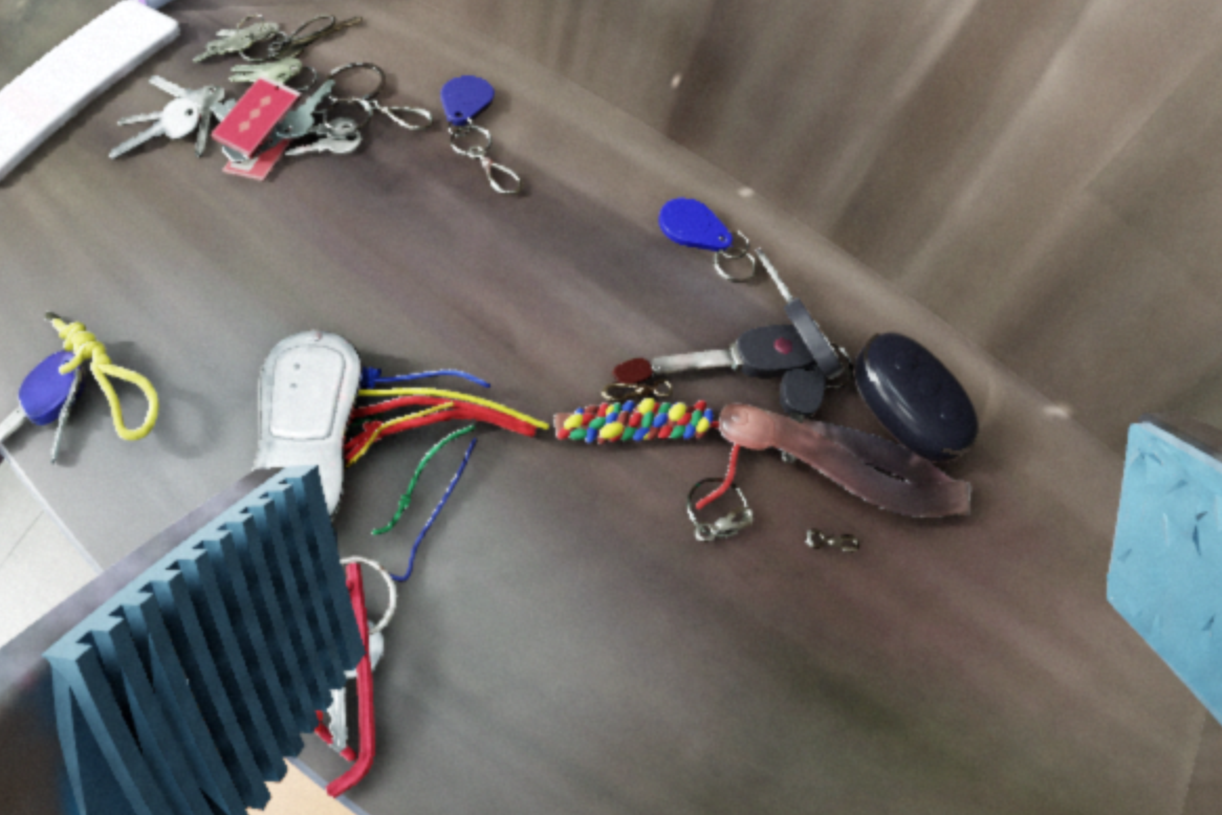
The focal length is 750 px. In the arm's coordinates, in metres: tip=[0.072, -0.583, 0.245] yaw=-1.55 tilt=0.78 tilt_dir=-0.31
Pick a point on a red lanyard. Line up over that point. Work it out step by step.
Red lanyard: pixel (365, 684)
Going straight down, the gripper lands at: (555, 705)
Error right in the image ≈ -0.069 m
Error up in the image ≈ 0.004 m
Image right, in the arm's axes = (cos(yaw), sin(yaw)) = (cos(-1.55), sin(-1.55)) = (0.021, -1.000)
Image up, in the arm's axes = (-sin(yaw), cos(yaw)) = (1.000, 0.021)
Move = error right · image right + error up · image up = -0.069 · (0.021, -1.000) + 0.004 · (1.000, 0.021) = (0.003, 0.069) m
Target = tip + move = (0.072, -0.583) + (0.003, 0.069) = (0.075, -0.514) m
Distance to move = √(0.003² + 0.069²) = 0.069 m
Lined up before moving (within 0.02 m)? 0.069 ≥ 0.02, so no
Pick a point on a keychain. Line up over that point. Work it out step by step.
Keychain: pixel (460, 101)
Going straight down, the gripper lands at: (555, 705)
Error right in the image ≈ -0.065 m
Error up in the image ≈ 0.302 m
Image right, in the arm's axes = (cos(yaw), sin(yaw)) = (cos(-1.55), sin(-1.55)) = (0.021, -1.000)
Image up, in the arm's axes = (-sin(yaw), cos(yaw)) = (1.000, 0.021)
Move = error right · image right + error up · image up = -0.065 · (0.021, -1.000) + 0.302 · (1.000, 0.021) = (0.301, 0.071) m
Target = tip + move = (0.072, -0.583) + (0.301, 0.071) = (0.373, -0.512) m
Distance to move = √(0.301² + 0.071²) = 0.309 m
Lined up before moving (within 0.02 m)? 0.309 ≥ 0.02, so no
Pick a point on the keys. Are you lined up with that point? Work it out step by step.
Keys: pixel (59, 382)
Going straight down, the gripper lands at: (555, 705)
Error right in the image ≈ -0.229 m
Error up in the image ≈ 0.114 m
Image right, in the arm's axes = (cos(yaw), sin(yaw)) = (cos(-1.55), sin(-1.55)) = (0.021, -1.000)
Image up, in the arm's axes = (-sin(yaw), cos(yaw)) = (1.000, 0.021)
Move = error right · image right + error up · image up = -0.229 · (0.021, -1.000) + 0.114 · (1.000, 0.021) = (0.109, 0.231) m
Target = tip + move = (0.072, -0.583) + (0.109, 0.231) = (0.181, -0.352) m
Distance to move = √(0.109² + 0.231²) = 0.255 m
Lined up (within 0.02 m)? 0.255 ≥ 0.02, so no
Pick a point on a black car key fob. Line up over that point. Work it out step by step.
Black car key fob: pixel (929, 420)
Going straight down, the gripper lands at: (555, 705)
Error right in the image ≈ 0.167 m
Error up in the image ≈ 0.120 m
Image right, in the arm's axes = (cos(yaw), sin(yaw)) = (cos(-1.55), sin(-1.55)) = (0.021, -1.000)
Image up, in the arm's axes = (-sin(yaw), cos(yaw)) = (1.000, 0.021)
Move = error right · image right + error up · image up = 0.167 · (0.021, -1.000) + 0.120 · (1.000, 0.021) = (0.124, -0.164) m
Target = tip + move = (0.072, -0.583) + (0.124, -0.164) = (0.196, -0.747) m
Distance to move = √(0.124² + (-0.164)²) = 0.206 m
Lined up before moving (within 0.02 m)? 0.206 ≥ 0.02, so no
